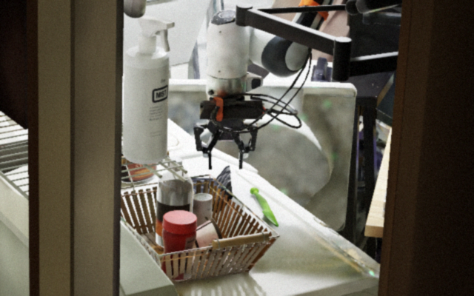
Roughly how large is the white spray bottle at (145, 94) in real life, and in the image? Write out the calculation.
True span ≈ 27.1 cm
Endpoints: (142, 164), (150, 16)
Apparent span = √((150 − 142)² + (164 − 16)²) = 148 px
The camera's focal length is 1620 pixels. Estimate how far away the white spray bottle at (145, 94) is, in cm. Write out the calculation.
Distance from the camera = focal length × true span ÷ apparent span = 1620 × 27.1 ÷ 148 = 296.6 cm
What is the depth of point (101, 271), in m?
2.474
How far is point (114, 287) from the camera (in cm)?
250.0
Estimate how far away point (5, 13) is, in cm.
245.4
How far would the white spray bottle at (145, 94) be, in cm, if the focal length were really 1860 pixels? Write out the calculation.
Distance from the camera = focal length × true span ÷ apparent span = 1860 × 27.1 ÷ 148 = 340.6 cm
